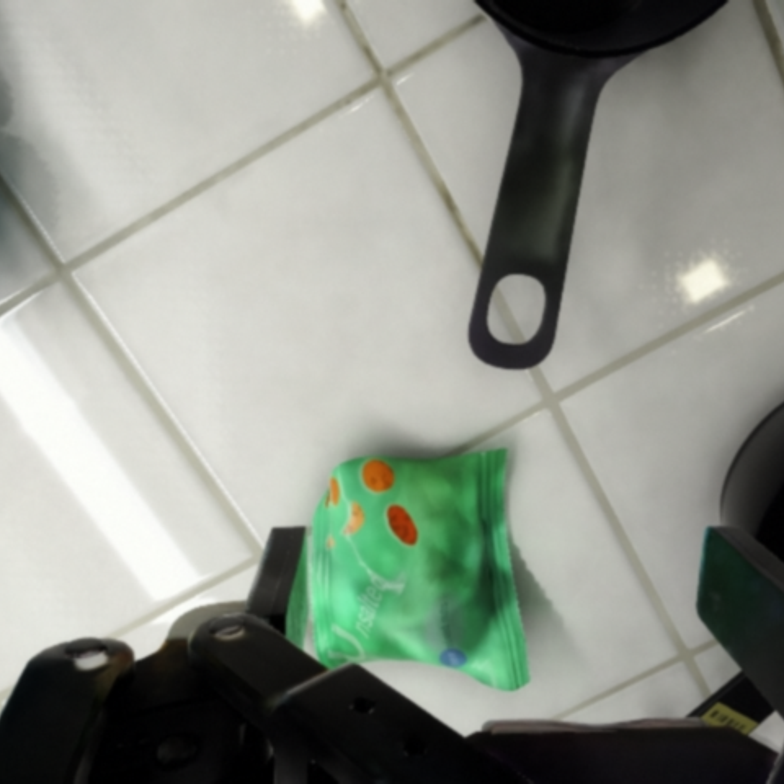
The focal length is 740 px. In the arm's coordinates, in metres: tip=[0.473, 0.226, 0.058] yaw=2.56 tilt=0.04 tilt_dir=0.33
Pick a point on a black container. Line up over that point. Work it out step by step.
Black container: pixel (547, 136)
Spot straight below the gripper: (463, 436)
Error right in the image ≈ 0.012 m
Error up in the image ≈ 0.091 m
Image right, in the arm's axes = (cos(yaw), sin(yaw)) = (cos(2.56), sin(2.56)) = (-0.836, 0.549)
Image up, in the arm's axes = (-sin(yaw), cos(yaw)) = (-0.549, -0.836)
Move = error right * image right + error up * image up = 0.012 * (-0.836, 0.549) + 0.091 * (-0.549, -0.836) = (-0.060, -0.069) m
Goal = tip + move = (0.473, 0.226) + (-0.060, -0.069) = (0.413, 0.157) m
Distance to move = sqrt((-0.060)^2 + (-0.069)^2) = 0.091 m
Lined up before moving (within 0.02 m)? 0.091 >= 0.02, so no
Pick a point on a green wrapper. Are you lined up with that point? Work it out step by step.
Green wrapper: pixel (443, 530)
Spot straight below the gripper: (463, 436)
Error right in the image ≈ -0.006 m
Error up in the image ≈ -0.027 m
Image right, in the arm's axes = (cos(yaw), sin(yaw)) = (cos(2.56), sin(2.56)) = (-0.836, 0.549)
Image up, in the arm's axes = (-sin(yaw), cos(yaw)) = (-0.549, -0.836)
Move = error right * image right + error up * image up = -0.006 * (-0.836, 0.549) + (-0.027) * (-0.549, -0.836) = (0.020, 0.019) m
Goal = tip + move = (0.473, 0.226) + (0.020, 0.019) = (0.493, 0.245) m
Distance to move = sqrt(0.020^2 + 0.019^2) = 0.028 m
Lined up (within 0.02 m)? 0.028 >= 0.02, so no
